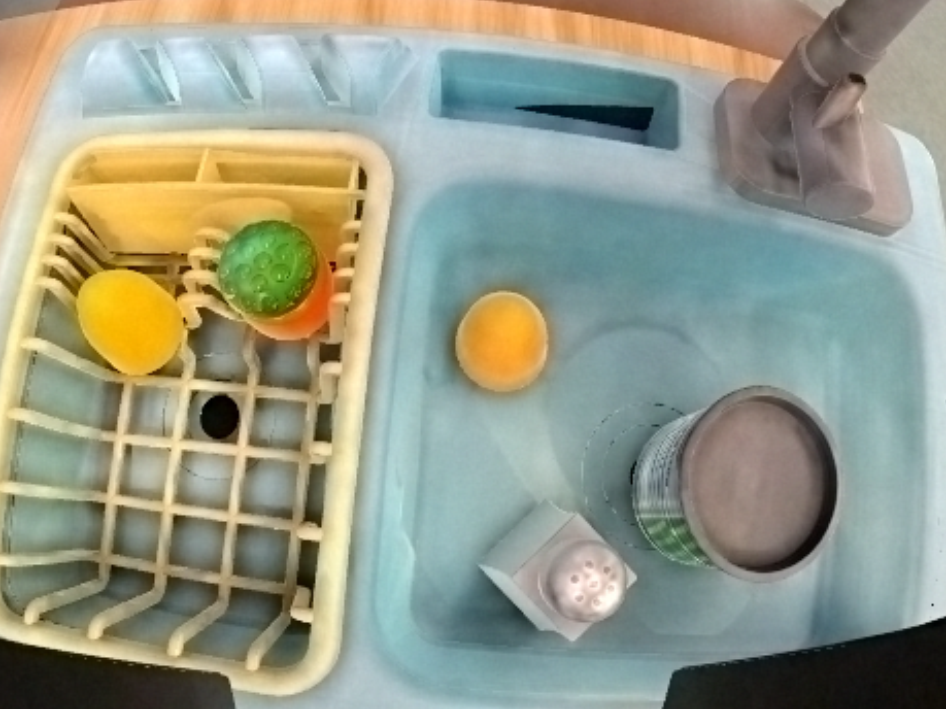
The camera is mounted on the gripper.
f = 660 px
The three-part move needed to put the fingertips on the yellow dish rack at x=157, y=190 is 9.8 cm left, 8.7 cm up and 14.2 cm forward.
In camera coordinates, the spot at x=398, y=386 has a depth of 21.2 cm.
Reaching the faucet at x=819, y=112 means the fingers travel 11.8 cm right, 11.6 cm up and 10.3 cm forward.
